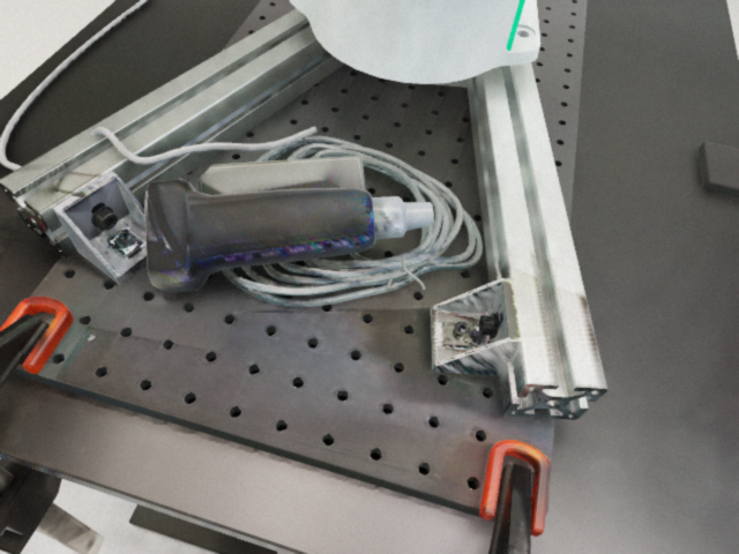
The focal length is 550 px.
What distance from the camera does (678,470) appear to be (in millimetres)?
296

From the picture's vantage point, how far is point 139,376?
290mm

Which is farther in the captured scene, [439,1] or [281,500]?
[439,1]

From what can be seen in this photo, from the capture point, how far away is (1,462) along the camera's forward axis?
1.035 ft

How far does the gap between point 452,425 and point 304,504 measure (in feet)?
0.277

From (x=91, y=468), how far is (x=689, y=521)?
0.303m

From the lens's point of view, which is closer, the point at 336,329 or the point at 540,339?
the point at 540,339

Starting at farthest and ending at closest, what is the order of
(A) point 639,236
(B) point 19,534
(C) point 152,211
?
(A) point 639,236, (B) point 19,534, (C) point 152,211

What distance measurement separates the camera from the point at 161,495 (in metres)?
0.269

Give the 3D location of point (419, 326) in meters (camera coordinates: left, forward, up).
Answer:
(-0.029, 0.321, -0.029)

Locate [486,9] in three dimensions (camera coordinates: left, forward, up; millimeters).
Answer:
(-72, 340, 165)

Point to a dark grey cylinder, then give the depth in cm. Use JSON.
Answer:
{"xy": [234, 202], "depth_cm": 29.9}

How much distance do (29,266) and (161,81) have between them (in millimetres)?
195

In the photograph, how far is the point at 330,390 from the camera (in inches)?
11.57

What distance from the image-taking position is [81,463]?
0.901 feet

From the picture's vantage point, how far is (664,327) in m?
0.349

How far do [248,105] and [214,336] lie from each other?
18.7 centimetres

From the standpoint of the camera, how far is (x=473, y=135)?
1.366 feet
